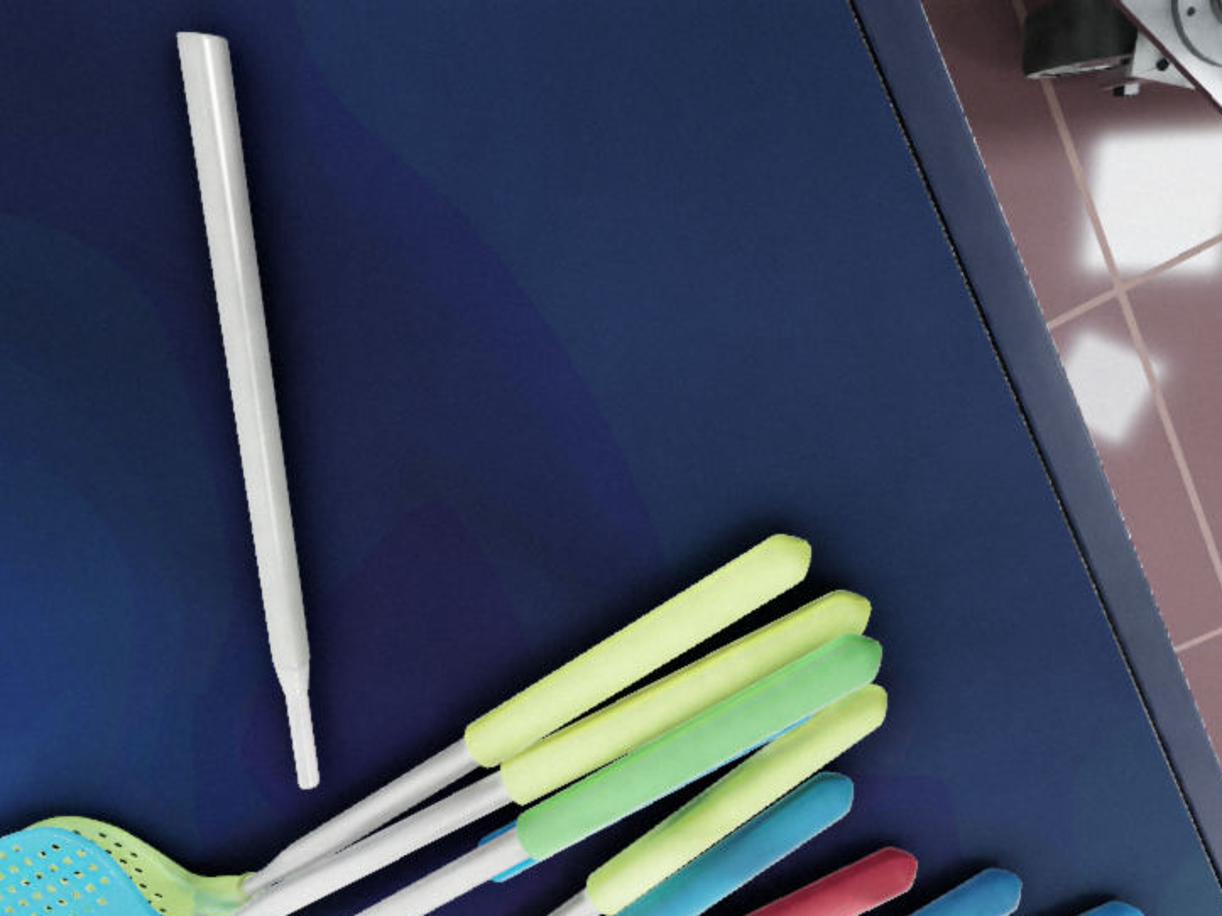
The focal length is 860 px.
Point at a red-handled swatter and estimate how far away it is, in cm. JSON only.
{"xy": [893, 874], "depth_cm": 22.2}
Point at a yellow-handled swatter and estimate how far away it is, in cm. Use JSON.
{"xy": [607, 881], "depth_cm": 22.3}
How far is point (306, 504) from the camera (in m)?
0.195
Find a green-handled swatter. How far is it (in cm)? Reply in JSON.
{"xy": [731, 717], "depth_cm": 19.0}
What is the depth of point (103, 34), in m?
0.159
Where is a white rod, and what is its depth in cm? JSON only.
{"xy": [212, 85], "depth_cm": 15.6}
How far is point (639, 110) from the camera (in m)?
0.164
